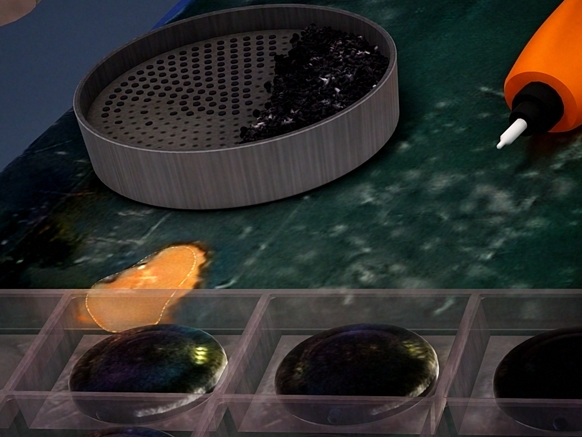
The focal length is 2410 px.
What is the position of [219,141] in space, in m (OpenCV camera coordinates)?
(-0.023, -0.025, 0.791)

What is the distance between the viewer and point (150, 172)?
78.0cm

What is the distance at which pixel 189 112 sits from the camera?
0.812 metres

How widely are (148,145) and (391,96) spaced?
0.269 feet

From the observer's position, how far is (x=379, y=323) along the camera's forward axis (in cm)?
68.5

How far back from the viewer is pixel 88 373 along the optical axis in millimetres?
685

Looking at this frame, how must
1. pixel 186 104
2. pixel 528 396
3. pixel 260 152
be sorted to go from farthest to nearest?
pixel 186 104 > pixel 260 152 > pixel 528 396

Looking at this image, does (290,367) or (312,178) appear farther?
(312,178)

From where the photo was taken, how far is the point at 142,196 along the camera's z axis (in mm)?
789

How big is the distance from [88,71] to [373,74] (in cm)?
10.0

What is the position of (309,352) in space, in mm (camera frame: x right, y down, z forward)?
(5, 37, 675)

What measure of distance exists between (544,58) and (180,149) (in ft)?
0.398

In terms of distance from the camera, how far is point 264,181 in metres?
0.773

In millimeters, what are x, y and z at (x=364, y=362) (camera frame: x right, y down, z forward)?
(20, 40, 664)

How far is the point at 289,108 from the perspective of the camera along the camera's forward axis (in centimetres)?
79.7

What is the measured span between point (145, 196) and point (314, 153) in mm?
58

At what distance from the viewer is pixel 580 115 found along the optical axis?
77.7cm

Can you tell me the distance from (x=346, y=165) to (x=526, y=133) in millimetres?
60

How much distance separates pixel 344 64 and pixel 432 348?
0.565ft

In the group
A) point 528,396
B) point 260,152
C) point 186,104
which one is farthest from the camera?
point 186,104

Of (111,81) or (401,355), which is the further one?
(111,81)

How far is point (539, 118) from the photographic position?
0.771m

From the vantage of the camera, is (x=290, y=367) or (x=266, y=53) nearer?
(x=290, y=367)
